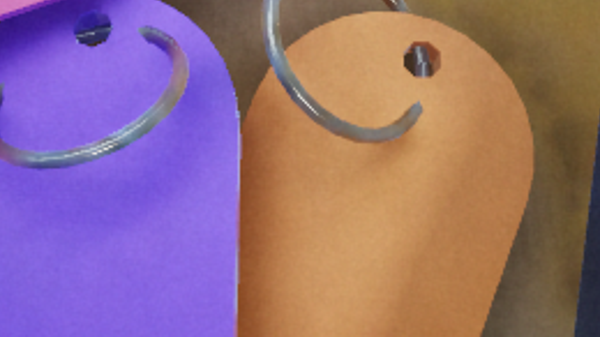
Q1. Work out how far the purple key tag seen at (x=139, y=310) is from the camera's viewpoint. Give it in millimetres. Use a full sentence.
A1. Looking through the camera, the purple key tag seen at (x=139, y=310) is about 82 mm away.

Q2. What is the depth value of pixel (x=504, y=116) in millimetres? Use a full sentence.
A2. The depth of pixel (x=504, y=116) is 95 mm.

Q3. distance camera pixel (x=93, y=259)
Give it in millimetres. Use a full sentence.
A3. The camera sees pixel (x=93, y=259) at a depth of 83 mm.

